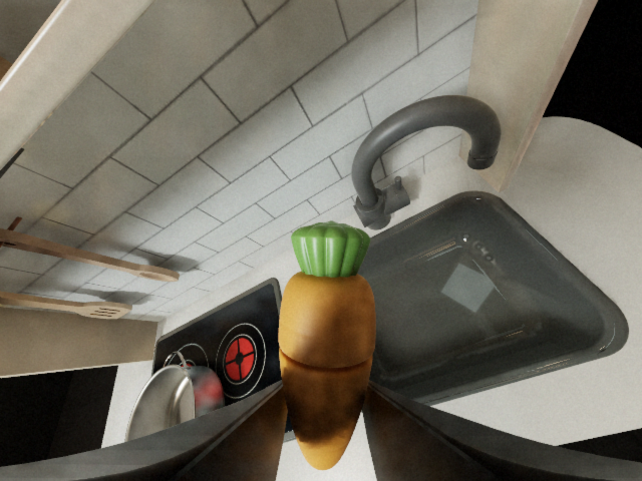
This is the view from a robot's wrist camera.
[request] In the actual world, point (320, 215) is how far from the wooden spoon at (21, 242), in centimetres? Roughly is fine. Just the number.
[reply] 28
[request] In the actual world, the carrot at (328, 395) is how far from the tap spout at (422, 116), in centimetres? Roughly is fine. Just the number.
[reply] 18
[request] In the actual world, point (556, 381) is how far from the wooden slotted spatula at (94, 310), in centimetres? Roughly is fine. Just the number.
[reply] 51
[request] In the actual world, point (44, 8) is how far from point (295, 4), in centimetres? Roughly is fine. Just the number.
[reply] 13
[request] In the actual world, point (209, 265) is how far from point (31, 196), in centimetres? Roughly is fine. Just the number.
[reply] 17
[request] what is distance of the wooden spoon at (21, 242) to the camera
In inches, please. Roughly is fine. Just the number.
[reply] 7
